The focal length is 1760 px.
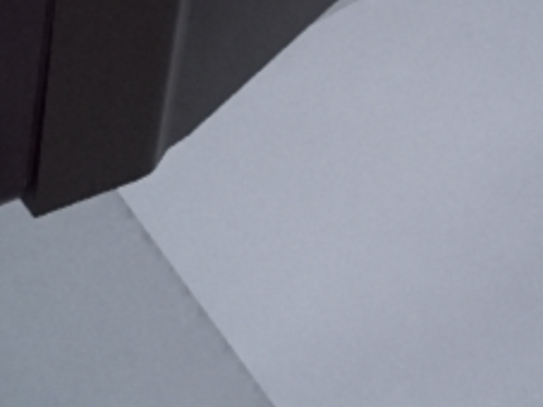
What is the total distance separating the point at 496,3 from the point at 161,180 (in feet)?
0.229

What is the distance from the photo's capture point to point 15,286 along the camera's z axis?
292 mm

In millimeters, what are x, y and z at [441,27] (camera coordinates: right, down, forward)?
(30, -32, 316)

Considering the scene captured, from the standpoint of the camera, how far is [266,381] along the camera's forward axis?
0.917 feet

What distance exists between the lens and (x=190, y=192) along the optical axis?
0.981ft

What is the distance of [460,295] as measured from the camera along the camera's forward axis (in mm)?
286

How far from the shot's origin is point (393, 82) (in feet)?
1.017

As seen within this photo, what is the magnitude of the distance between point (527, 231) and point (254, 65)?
0.510ft

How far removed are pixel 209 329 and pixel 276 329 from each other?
1.1cm

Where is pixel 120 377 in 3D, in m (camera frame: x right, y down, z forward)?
(-0.024, 0.028, 0.283)

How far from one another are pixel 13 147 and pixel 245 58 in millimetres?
24

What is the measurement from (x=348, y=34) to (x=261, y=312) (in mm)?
58

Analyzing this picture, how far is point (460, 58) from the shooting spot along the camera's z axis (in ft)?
1.024

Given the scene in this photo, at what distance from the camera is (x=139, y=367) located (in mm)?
283

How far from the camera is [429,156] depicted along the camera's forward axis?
30.1cm

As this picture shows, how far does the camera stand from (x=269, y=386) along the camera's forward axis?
0.279 meters

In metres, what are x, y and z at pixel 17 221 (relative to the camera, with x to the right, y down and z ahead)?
(-0.042, 0.003, 0.299)
